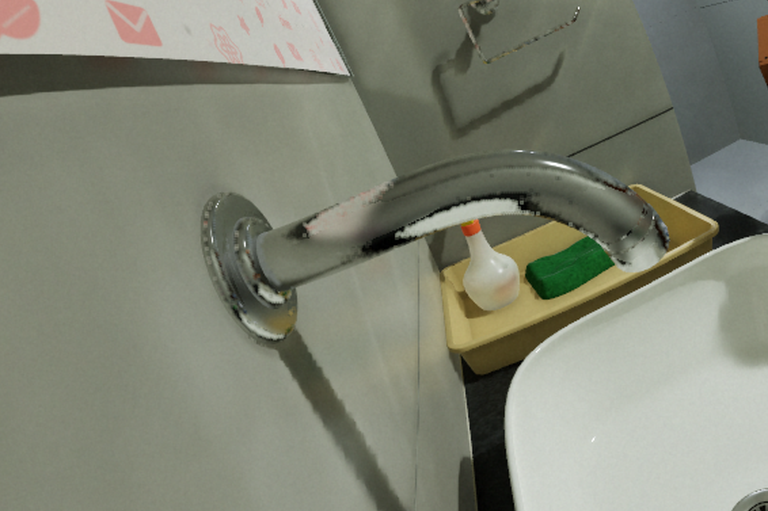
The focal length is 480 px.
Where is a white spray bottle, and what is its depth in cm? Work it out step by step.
Position in the image: (498, 273)
Endpoints: (491, 246), (491, 310)
Span in pixels = 310 - 246 = 64 px
True span ~ 10.5 cm
Distance = focal length * true span / span in pixels = 480 * 10.5 / 64 = 78.8 cm
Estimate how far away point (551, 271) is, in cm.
73.7
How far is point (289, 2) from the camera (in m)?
0.52
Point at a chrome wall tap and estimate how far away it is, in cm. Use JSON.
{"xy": [628, 235], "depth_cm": 15.9}
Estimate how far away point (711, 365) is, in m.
0.35
